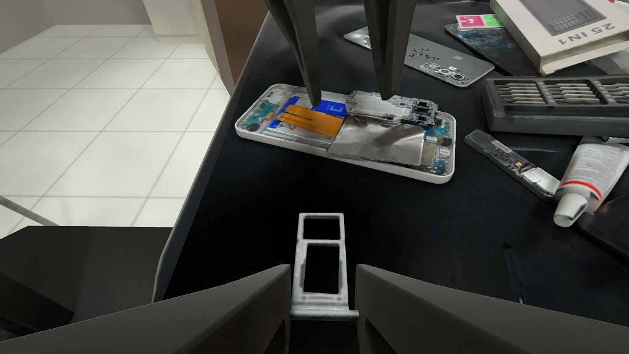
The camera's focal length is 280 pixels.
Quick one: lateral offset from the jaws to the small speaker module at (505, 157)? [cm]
13.0 cm right.

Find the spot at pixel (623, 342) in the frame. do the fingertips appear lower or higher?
Higher.

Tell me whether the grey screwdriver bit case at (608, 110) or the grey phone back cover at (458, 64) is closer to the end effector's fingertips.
The grey screwdriver bit case.

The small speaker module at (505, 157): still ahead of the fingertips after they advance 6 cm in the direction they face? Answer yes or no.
Yes.

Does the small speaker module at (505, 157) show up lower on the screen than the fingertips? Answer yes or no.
No.

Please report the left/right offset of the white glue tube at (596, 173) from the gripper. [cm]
16.2 cm right.

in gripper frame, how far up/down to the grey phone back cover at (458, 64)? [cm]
11.0 cm up.

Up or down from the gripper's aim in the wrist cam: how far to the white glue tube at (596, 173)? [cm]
1.8 cm up.

